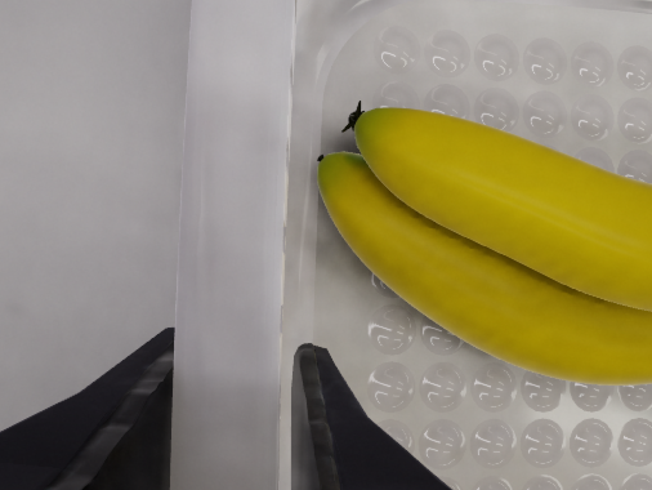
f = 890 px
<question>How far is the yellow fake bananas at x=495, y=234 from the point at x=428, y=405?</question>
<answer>7.4 centimetres</answer>
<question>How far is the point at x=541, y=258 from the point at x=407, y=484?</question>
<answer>14.6 centimetres</answer>
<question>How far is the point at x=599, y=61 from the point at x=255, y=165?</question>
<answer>20.4 centimetres</answer>
